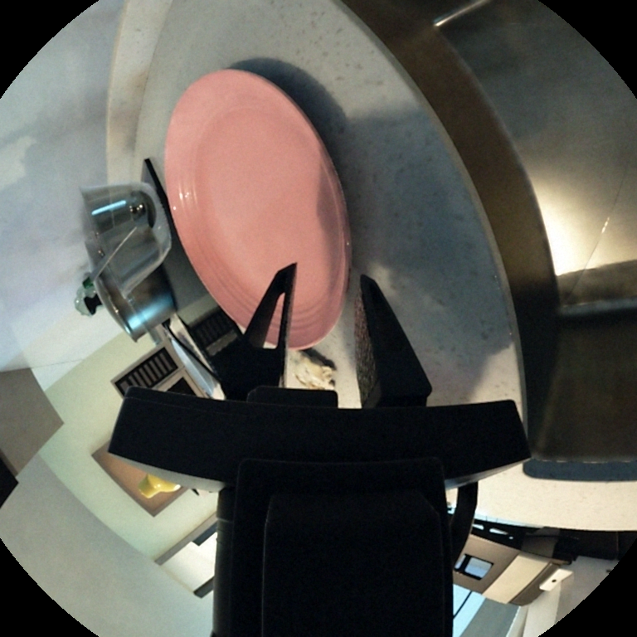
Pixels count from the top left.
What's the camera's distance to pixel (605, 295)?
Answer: approximately 17.6 cm
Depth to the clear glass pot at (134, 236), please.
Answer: approximately 24.3 cm
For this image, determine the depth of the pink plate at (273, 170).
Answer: approximately 13.8 cm
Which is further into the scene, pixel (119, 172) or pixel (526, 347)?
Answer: pixel (119, 172)
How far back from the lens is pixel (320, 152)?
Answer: approximately 8.7 cm
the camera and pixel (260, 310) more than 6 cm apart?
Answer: yes
